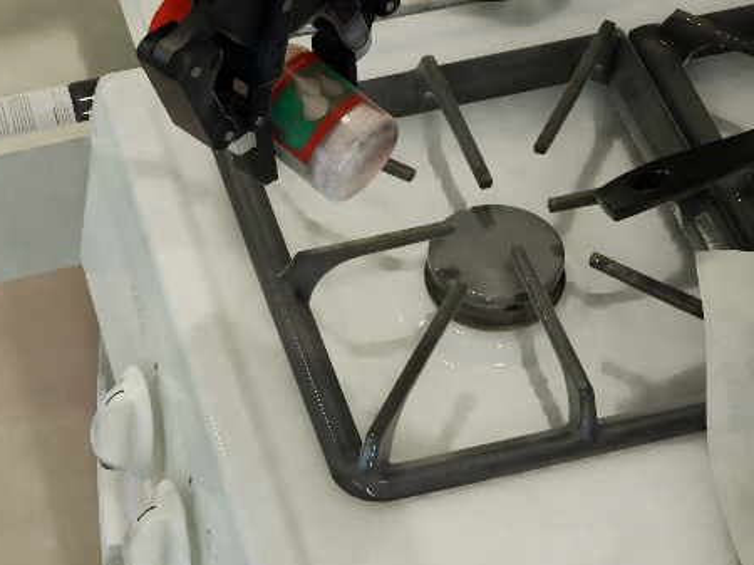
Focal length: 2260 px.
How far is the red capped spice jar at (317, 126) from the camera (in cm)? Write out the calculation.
True span ≈ 4.4 cm
Opposite edges: (286, 165), (351, 85)
Apparent span = √((351 - 286)² + (165 - 85)²) = 103 px
Distance from the camera = focal length · true span / apparent span = 2260 · 4.4 / 103 = 96.5 cm
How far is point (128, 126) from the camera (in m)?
1.178
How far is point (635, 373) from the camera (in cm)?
110.5
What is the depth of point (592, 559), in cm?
100.0
